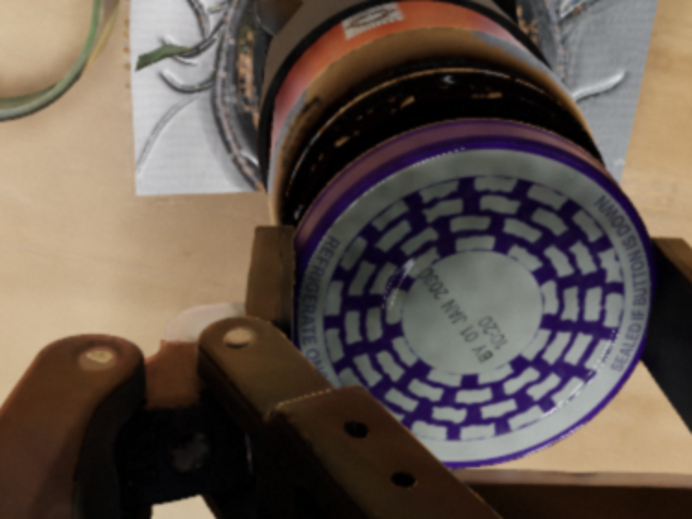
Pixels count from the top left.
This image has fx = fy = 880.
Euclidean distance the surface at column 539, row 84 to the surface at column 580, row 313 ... 0.045 m
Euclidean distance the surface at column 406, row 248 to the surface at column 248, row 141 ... 0.148 m
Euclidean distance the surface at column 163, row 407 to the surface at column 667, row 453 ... 0.293 m
